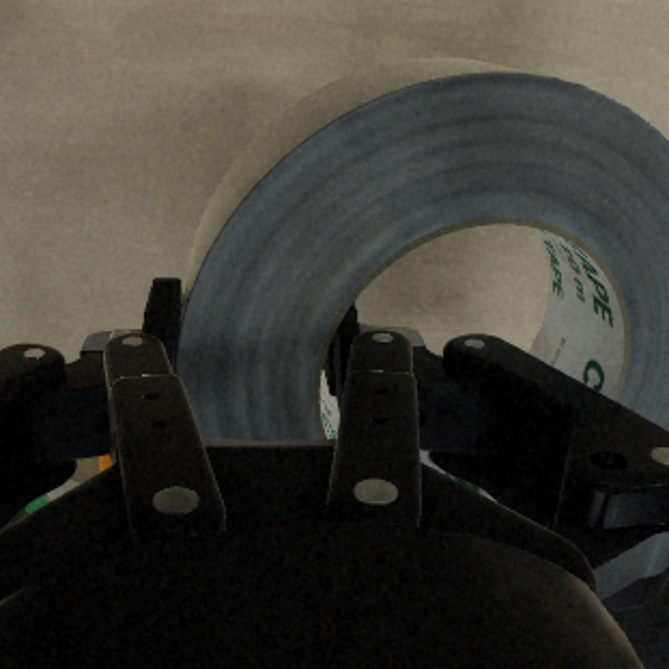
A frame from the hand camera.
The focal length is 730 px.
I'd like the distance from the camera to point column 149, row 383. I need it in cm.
approx. 11.4 cm
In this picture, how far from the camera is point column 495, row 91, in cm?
approx. 13.8 cm
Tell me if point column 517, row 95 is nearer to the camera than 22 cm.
yep
